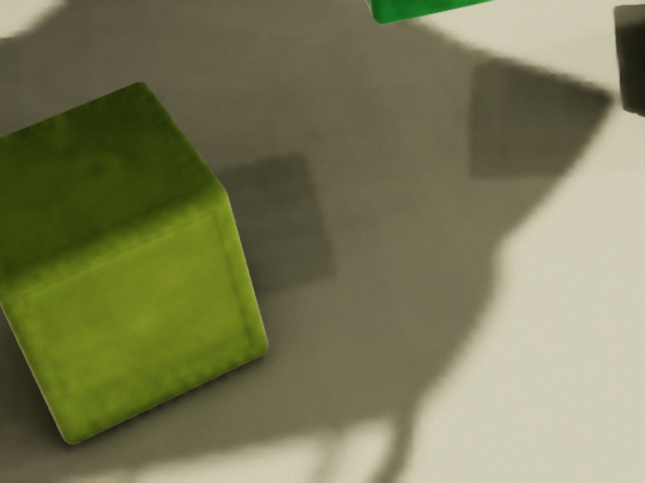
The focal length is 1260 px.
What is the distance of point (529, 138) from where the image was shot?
34.7cm

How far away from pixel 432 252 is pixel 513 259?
0.02 m

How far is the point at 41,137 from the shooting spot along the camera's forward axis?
0.29 m

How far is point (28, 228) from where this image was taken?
0.879ft

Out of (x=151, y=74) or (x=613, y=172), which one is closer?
(x=613, y=172)

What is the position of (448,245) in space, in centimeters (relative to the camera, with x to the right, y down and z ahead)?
(3.2, 0.1, 32.0)

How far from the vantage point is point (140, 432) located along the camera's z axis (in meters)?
0.29

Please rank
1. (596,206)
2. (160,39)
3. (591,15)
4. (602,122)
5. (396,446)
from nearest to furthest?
(396,446), (596,206), (602,122), (591,15), (160,39)

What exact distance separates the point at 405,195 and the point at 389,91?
49 mm

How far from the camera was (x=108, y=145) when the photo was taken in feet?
0.94

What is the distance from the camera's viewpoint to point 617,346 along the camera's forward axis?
28.7 cm

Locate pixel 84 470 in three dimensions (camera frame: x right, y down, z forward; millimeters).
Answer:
(-54, 52, 285)

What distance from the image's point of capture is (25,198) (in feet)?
0.91

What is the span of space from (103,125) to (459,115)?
0.11 m

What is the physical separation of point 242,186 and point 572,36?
0.11 meters

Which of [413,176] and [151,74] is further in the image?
[151,74]

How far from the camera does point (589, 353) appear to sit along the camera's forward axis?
287 mm
